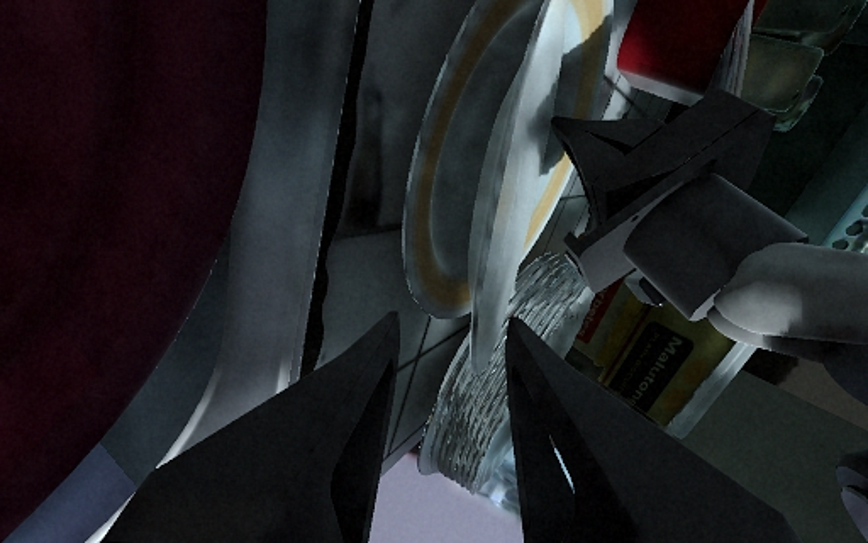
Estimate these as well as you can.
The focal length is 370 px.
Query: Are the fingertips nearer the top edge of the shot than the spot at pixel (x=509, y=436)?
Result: Yes.
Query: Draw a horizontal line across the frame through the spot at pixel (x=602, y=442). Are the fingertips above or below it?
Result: The fingertips appear above the spot at pixel (x=602, y=442) in the frame.
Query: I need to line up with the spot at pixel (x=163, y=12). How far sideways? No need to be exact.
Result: Something like 7 cm to the left.
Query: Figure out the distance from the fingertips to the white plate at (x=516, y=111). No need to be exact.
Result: 7 cm from the fingertips.
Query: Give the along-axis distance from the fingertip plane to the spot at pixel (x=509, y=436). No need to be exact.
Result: Still 17 cm.
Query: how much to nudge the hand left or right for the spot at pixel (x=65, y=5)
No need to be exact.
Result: About 9 cm to the left, I think.
